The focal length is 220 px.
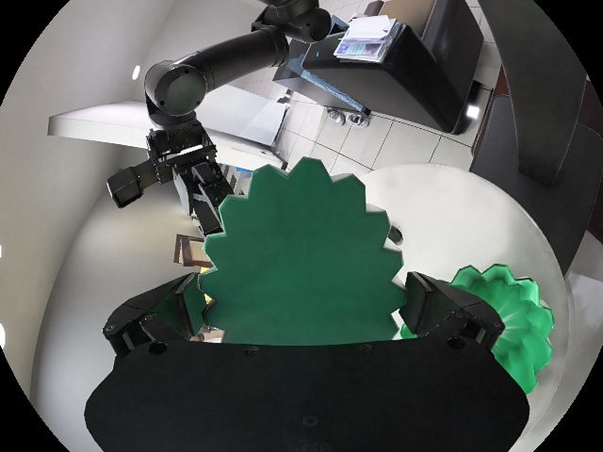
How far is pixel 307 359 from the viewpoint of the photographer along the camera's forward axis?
0.041m

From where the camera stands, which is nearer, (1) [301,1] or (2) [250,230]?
(2) [250,230]

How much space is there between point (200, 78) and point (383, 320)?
331 millimetres

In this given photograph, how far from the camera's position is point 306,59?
104.2 centimetres

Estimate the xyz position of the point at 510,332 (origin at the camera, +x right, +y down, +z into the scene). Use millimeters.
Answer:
(244, 125, 157)

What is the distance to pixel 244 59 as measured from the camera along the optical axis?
0.268 metres

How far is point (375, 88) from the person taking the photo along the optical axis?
3.015 ft

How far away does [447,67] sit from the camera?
0.701 meters

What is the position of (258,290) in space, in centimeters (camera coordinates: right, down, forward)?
(-1.9, 2.9, 9.6)

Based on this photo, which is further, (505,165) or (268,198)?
(505,165)

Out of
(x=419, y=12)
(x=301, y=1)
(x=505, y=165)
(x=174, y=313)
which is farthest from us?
(x=419, y=12)

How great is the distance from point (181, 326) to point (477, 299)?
132 millimetres

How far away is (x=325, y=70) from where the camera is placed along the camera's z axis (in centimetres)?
96.6

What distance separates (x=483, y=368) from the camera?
2.9cm

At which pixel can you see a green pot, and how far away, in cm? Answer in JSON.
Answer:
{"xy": [288, 229], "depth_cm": 9.6}

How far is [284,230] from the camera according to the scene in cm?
9.6

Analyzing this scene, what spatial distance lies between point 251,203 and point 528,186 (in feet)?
3.162

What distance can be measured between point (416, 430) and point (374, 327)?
0.079 metres
